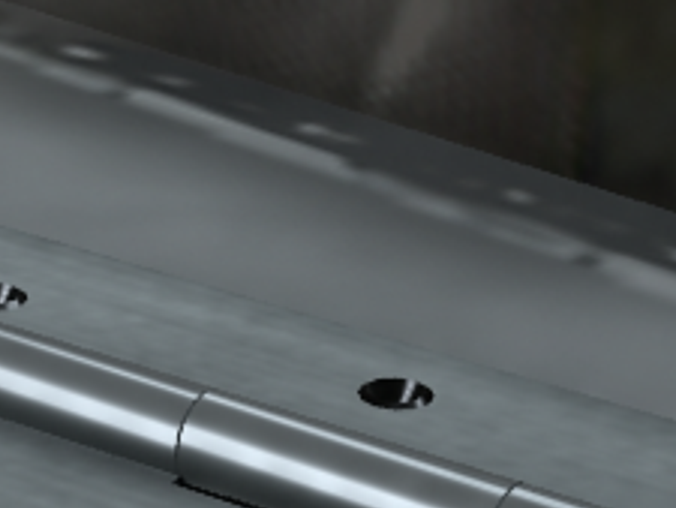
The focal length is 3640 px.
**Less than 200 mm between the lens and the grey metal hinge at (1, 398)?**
No.

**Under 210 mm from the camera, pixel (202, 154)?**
No.

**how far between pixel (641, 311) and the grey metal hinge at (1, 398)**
About 60 mm apart.

